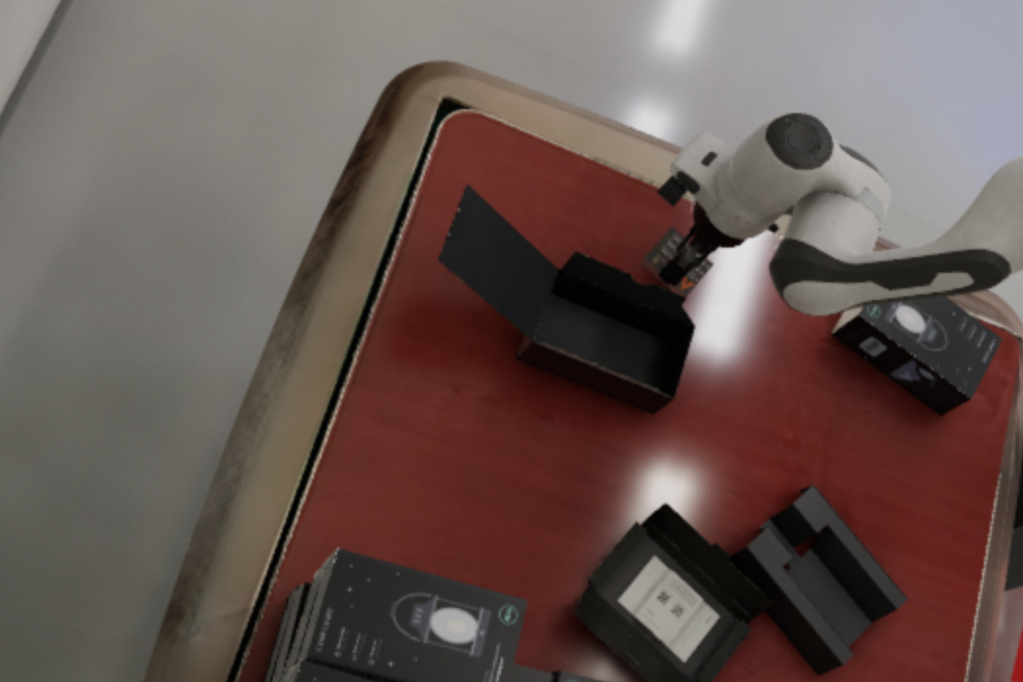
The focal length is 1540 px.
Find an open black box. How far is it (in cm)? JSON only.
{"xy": [628, 351], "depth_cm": 186.6}
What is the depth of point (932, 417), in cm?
198.9
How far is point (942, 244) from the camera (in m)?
1.55
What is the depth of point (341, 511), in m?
1.69
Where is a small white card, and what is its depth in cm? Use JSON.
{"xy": [667, 618], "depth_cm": 176.7}
